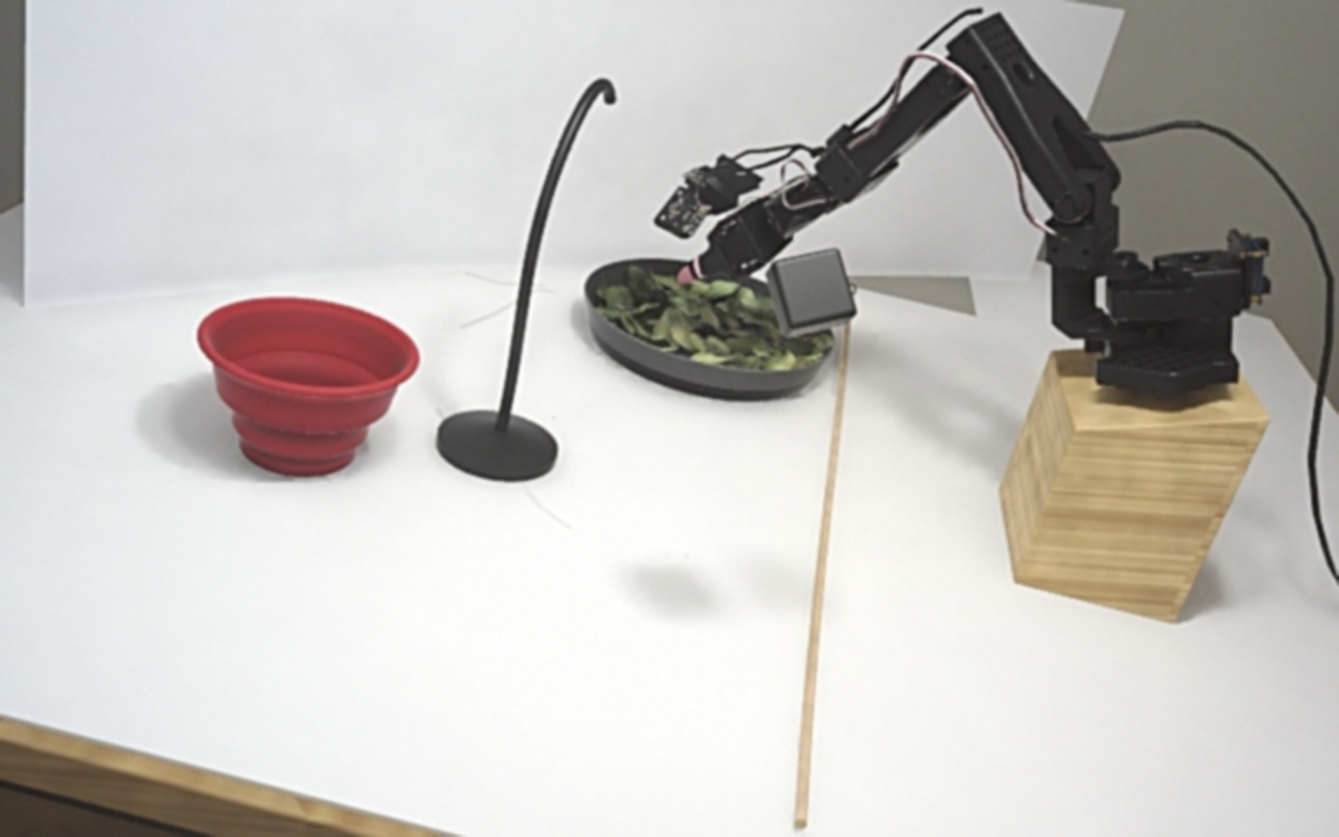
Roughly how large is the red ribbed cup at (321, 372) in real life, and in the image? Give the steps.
Physical span: about 12.6 cm
Edges: (230, 409), (411, 336)
Apparent span = sqrt((411 - 230)^2 + (409 - 336)^2) = 195 px
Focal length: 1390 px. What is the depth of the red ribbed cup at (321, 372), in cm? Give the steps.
Distance from the camera = focal length * physical span / apparent span = 1390 * 12.6 / 195 = 89.8 cm
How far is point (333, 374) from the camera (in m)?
0.921
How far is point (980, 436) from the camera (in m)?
1.148
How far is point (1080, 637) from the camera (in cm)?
90.7
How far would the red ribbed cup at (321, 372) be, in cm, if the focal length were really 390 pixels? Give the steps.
Distance from the camera = focal length * physical span / apparent span = 390 * 12.6 / 195 = 25.2 cm
